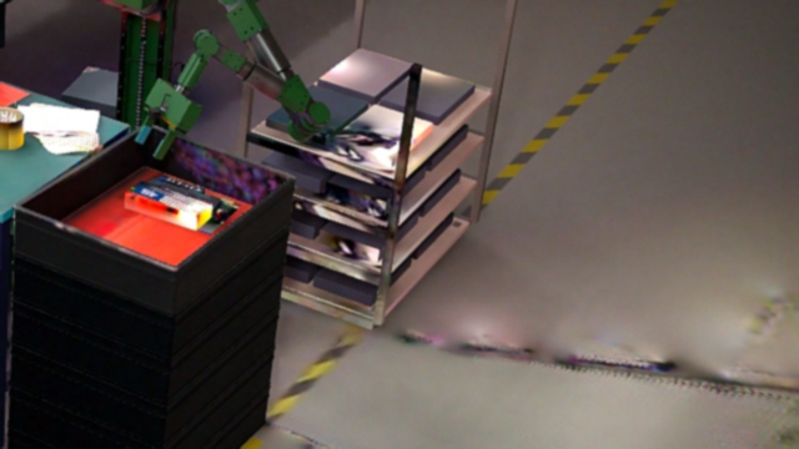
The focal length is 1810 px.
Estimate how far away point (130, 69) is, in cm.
511.8
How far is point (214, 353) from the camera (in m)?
4.383
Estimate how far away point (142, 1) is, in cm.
466.7
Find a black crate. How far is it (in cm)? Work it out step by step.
Position in the image: (119, 266)
Endpoints: (52, 181), (253, 253)
Size in the image = √((253 − 52)² + (253 − 181)²) = 214 px
Physical size ≈ 50.6 cm
Depth = focal length × physical size ÷ size in the image = 1810 × 50.6 ÷ 214 = 428.0 cm
